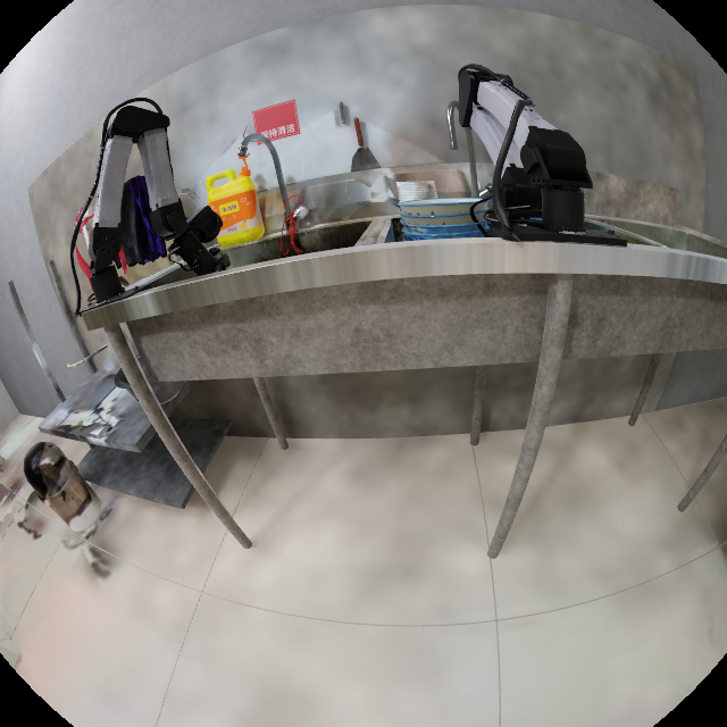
camera range to the grey tap at (280, 180) (cm) = 76.6
nearer item, point (553, 141) vs the cylindrical container at (76, 502) = point (553, 141)
point (633, 425) to point (181, 423) dist (cm) = 220.3
range to point (181, 423) (cm) = 142.4
